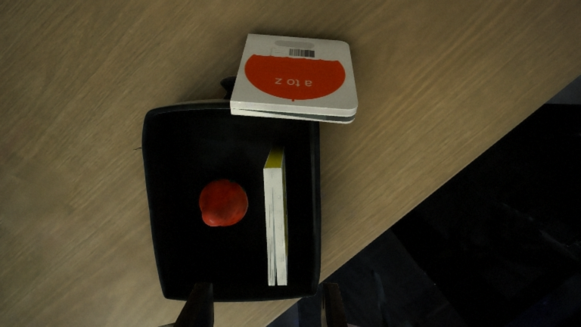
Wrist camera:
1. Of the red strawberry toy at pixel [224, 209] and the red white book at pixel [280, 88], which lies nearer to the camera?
Should be the red white book.
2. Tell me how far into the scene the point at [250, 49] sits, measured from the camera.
About 11.3 inches.
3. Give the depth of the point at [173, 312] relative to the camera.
It's roughly 14.5 inches from the lens.
